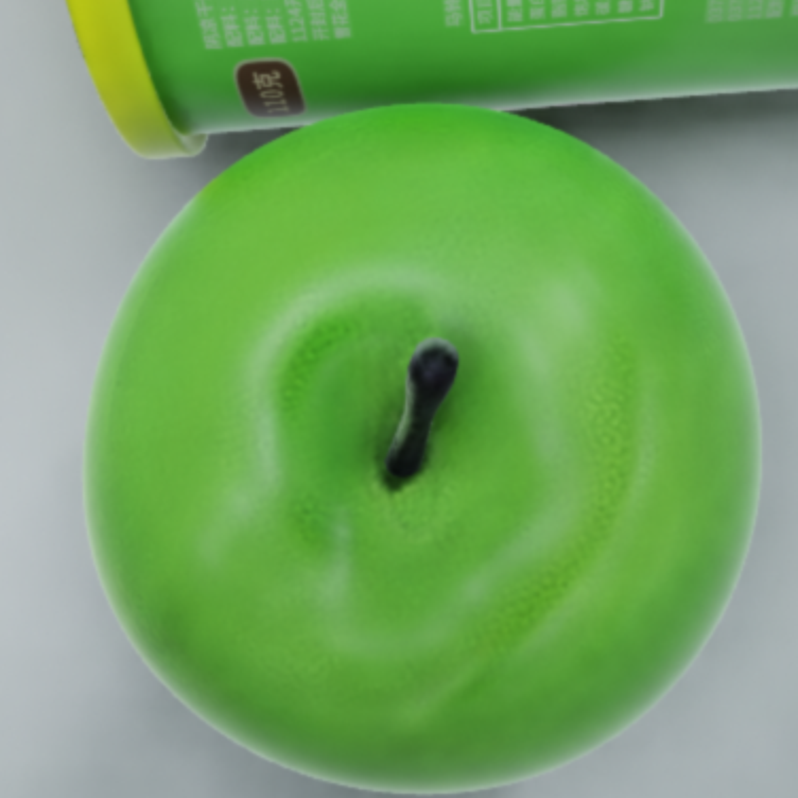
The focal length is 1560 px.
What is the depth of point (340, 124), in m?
0.168
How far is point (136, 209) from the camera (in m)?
0.230
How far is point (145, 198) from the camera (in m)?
0.230
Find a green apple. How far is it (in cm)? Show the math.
Location: (438, 567)
Opposite edges: (422, 103), (422, 793)
Size in the image = 793 − 103 = 690 px
Actual size ≈ 7.4 cm
Depth = focal length × actual size ÷ size in the image = 1560 × 7.4 ÷ 690 = 16.7 cm
